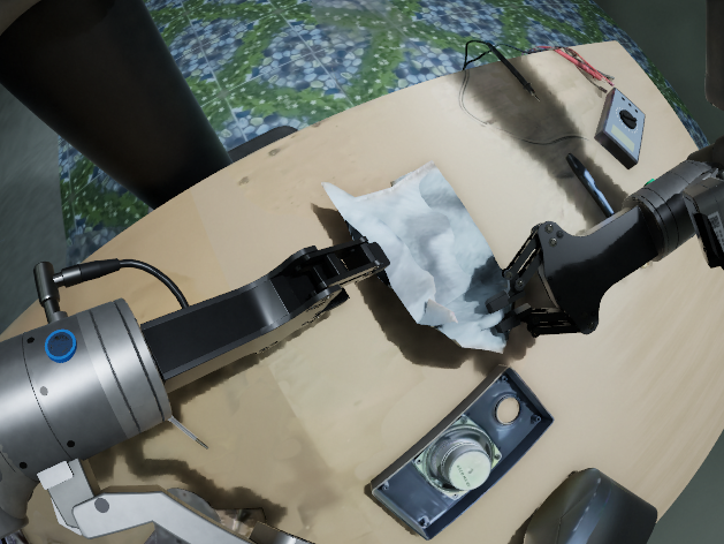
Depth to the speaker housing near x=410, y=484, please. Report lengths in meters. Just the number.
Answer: 0.256
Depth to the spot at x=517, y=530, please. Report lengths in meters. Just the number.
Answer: 0.247
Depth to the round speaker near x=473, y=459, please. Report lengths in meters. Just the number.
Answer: 0.231
